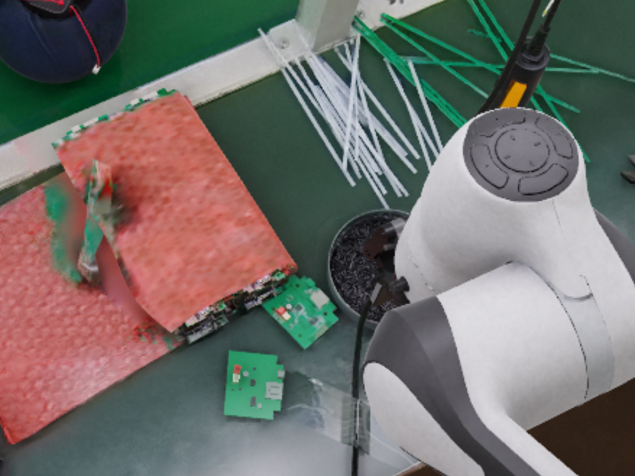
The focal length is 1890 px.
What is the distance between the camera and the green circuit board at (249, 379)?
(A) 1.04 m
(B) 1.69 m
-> (B) 1.69 m
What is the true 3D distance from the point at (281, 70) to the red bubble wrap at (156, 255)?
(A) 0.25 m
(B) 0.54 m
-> (A) 0.25 m
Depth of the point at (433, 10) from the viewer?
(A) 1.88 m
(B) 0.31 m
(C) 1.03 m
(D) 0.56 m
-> (A) 1.88 m
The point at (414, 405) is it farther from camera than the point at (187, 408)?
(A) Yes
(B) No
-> (B) No
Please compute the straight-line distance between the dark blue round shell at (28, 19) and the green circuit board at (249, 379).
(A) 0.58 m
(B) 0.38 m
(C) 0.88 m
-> (B) 0.38 m
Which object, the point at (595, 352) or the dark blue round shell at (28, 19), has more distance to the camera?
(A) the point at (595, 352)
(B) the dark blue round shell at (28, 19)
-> (B) the dark blue round shell at (28, 19)
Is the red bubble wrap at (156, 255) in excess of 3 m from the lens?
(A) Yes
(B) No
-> (B) No
